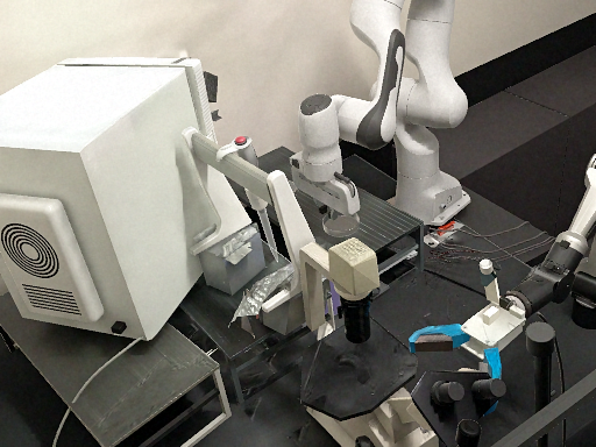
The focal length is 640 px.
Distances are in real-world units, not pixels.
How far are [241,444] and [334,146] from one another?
65.0cm

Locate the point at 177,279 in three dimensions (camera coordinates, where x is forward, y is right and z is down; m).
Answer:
(1.333, -0.251, 0.118)

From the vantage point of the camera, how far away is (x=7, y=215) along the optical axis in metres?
1.132

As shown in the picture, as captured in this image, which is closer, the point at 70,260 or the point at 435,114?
the point at 70,260

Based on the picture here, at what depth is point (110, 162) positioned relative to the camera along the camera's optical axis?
3.583 ft

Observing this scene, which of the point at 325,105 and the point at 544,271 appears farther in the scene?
the point at 325,105

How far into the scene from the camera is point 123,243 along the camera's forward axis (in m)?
1.154

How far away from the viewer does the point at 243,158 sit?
1180 millimetres

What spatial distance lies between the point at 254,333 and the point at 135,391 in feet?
0.842

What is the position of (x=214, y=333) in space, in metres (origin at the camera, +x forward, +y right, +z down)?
(1.322, -0.172, 0.228)

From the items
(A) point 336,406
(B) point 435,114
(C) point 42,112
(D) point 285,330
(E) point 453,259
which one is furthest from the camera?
(E) point 453,259

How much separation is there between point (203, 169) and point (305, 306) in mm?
344

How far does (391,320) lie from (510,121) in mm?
1138

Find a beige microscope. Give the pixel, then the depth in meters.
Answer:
(370, 381), 1.137 meters

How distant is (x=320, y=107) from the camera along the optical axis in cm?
134.0

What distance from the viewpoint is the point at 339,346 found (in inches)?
47.90

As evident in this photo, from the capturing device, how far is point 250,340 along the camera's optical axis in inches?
50.95

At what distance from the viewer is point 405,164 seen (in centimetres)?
166.9
